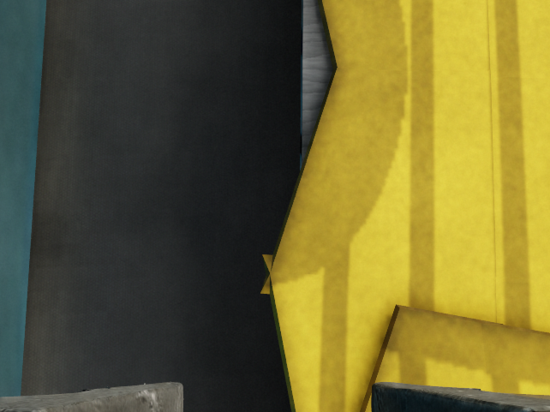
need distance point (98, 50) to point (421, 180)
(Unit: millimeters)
207 mm
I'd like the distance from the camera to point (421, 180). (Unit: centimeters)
20.6 cm
